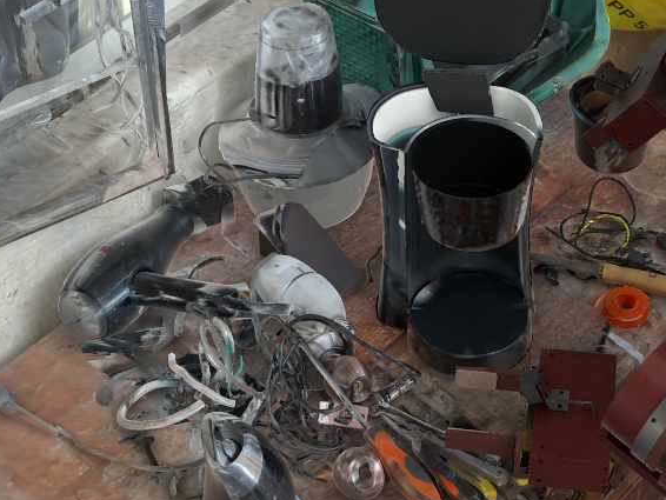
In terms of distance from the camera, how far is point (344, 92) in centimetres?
211.7

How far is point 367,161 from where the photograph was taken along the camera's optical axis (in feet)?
6.823

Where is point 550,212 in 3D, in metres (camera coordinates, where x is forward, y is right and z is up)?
(2.149, 0.268, 0.046)

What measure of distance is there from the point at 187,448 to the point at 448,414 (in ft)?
0.929

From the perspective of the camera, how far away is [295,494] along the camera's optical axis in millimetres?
1820

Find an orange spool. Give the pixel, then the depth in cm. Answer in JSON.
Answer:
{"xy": [640, 310], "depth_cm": 198.8}

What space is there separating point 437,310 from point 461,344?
0.200 ft

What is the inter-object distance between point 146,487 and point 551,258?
0.561 m

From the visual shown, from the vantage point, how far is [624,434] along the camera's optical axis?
1.300 metres

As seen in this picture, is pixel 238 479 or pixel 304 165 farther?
pixel 304 165

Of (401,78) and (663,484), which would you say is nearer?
(663,484)

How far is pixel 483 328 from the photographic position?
6.368 ft

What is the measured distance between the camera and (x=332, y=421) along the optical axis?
1863 mm

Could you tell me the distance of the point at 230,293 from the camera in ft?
6.264

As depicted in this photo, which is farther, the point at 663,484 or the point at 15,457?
the point at 15,457

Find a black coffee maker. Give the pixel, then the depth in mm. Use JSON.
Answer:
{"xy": [455, 126], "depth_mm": 1859}

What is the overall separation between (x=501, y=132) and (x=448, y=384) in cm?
29.0

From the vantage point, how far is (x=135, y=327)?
2017mm

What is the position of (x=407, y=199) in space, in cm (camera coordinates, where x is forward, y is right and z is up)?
(187.0, 8.0, 5.4)

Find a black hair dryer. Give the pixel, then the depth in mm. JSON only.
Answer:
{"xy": [128, 275], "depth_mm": 1968}
